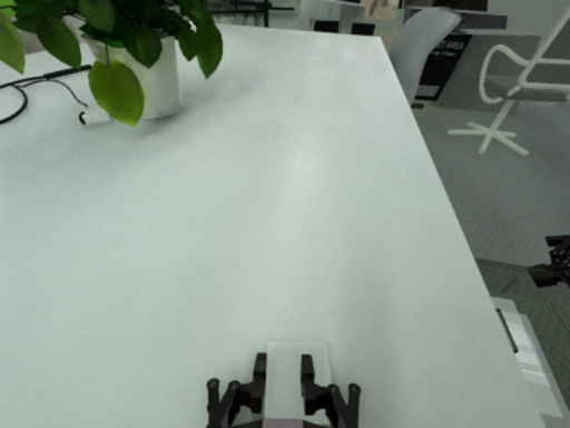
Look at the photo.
- Given the white power adapter at <90, 117> and the green plant at <138, 38>, return the one farther from the camera.
- the white power adapter
- Which is further off, pixel <176, 81> or pixel <277, 420>?
- pixel <176, 81>
- distance from camera to the black cable at <25, 104>?
- 50 cm
- is pixel <177, 81> more distant from the lens than pixel <98, 59>
True or false?
- true
- Kindly provide the distance between the white power adapter at <90, 117> and pixel <98, 59>.
- 10 cm
